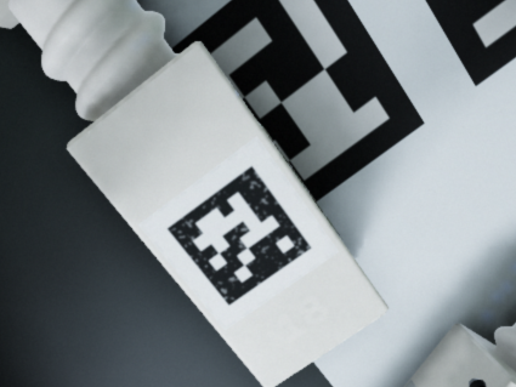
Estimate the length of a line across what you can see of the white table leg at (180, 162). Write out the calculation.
Real span ≈ 3.0 cm
Opposite edges: (116, 209), (251, 111)
Apparent span = √((251 - 116)² + (209 - 111)²) = 167 px
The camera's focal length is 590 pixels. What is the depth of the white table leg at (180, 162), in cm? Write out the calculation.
Distance = focal length × real span / apparent span = 590 × 3.0 / 167 = 10.6 cm
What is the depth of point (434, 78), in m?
0.131
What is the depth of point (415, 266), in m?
0.145
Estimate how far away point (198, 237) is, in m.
0.110
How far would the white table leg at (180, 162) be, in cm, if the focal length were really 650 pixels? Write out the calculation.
Distance = focal length × real span / apparent span = 650 × 3.0 / 167 = 11.7 cm
